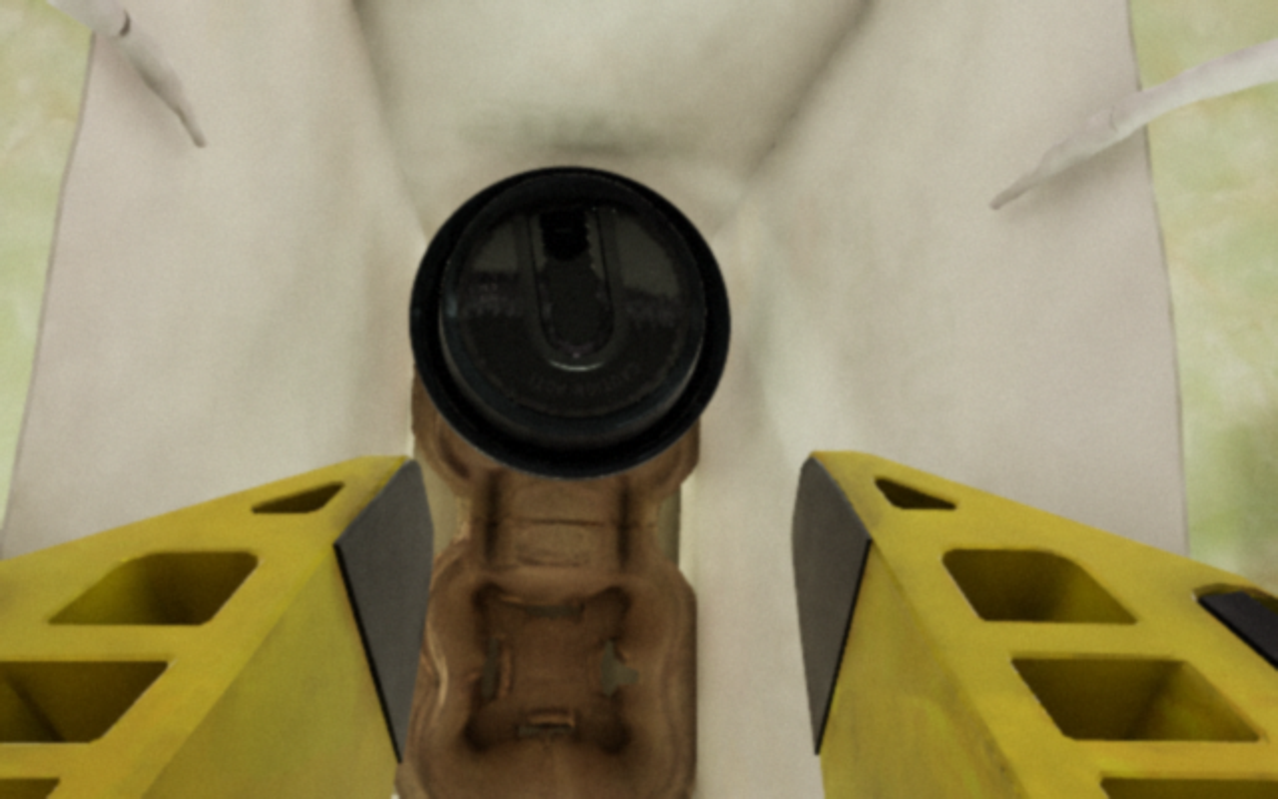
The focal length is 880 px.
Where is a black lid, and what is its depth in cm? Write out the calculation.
Location: (570, 304)
Opposite edges: (409, 323), (730, 323)
Apparent span = 730 − 409 = 321 px
True span ≈ 8.9 cm
Depth = focal length × true span / apparent span = 880 × 8.9 / 321 = 24.4 cm
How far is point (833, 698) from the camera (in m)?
0.077
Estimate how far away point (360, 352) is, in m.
0.232
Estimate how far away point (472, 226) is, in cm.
23.1
